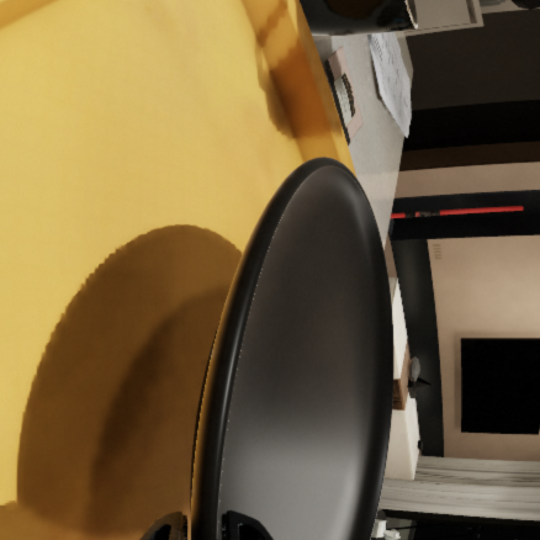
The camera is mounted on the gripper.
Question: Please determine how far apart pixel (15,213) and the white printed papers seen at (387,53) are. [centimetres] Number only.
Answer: 76.8

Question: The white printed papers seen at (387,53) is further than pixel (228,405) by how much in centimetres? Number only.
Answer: 66.7

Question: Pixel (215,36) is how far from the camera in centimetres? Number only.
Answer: 24.7

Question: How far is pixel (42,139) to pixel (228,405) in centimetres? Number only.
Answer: 11.0

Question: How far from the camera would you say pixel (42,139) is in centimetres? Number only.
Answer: 14.3

